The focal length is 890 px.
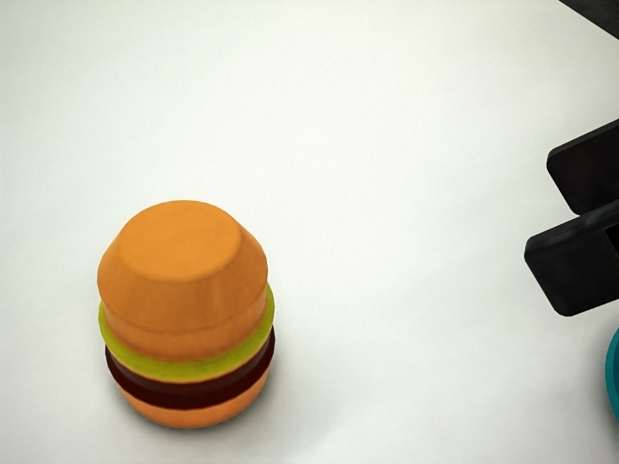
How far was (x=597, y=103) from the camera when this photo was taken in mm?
416

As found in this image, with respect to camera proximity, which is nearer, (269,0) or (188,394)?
(188,394)

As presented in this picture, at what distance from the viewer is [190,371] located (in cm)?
25.3

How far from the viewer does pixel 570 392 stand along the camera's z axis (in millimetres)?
289

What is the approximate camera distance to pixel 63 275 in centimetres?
32.5

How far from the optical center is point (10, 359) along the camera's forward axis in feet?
0.969

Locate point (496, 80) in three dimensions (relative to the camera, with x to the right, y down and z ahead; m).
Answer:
(0.090, -0.073, 0.429)

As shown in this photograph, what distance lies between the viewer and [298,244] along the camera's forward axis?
0.340 meters

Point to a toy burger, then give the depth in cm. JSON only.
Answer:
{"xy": [185, 354], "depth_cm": 25.1}

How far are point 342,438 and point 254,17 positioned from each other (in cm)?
26.8

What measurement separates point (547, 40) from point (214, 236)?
0.902 ft

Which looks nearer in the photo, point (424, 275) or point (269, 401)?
point (269, 401)

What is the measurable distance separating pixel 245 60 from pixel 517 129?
137 millimetres

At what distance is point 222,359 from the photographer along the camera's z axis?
25.5cm

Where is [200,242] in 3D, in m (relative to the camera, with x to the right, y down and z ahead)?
(-0.030, 0.003, 0.249)

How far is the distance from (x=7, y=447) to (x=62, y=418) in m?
0.018

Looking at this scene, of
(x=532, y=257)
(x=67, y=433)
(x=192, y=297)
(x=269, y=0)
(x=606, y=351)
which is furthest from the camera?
(x=269, y=0)

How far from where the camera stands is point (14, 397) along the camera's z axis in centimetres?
28.4
